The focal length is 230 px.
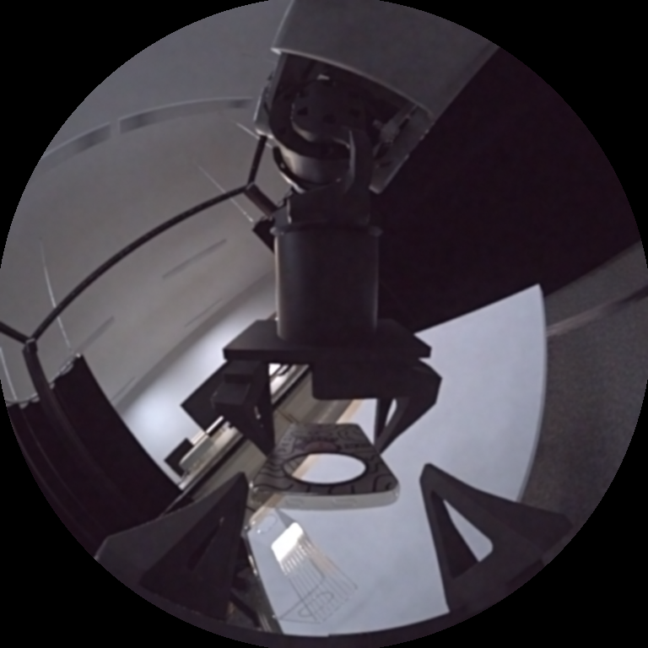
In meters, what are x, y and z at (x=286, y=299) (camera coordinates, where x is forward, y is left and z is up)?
(0.108, 0.018, 0.012)

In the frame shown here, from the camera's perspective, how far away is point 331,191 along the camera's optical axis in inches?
3.14

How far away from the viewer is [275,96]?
0.079 metres

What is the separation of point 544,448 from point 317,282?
950 mm

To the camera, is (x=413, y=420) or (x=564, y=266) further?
(x=564, y=266)

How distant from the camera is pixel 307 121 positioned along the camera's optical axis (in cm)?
7.2

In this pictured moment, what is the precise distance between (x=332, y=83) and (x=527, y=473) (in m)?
0.387

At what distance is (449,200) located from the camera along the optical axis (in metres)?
1.009

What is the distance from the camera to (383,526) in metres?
0.229

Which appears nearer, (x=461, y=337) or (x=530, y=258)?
(x=461, y=337)

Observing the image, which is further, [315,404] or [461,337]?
[315,404]

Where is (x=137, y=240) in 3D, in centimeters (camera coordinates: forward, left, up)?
(100.1, 115.2, 51.5)

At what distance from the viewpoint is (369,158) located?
73mm

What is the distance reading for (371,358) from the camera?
0.103 m

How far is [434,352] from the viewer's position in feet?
1.799

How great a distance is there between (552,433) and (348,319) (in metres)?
0.952

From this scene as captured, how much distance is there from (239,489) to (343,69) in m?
0.256

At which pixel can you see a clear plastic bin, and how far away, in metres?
[313,579], 0.186 metres

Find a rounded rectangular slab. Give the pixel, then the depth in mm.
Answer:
(307, 494), 87 mm
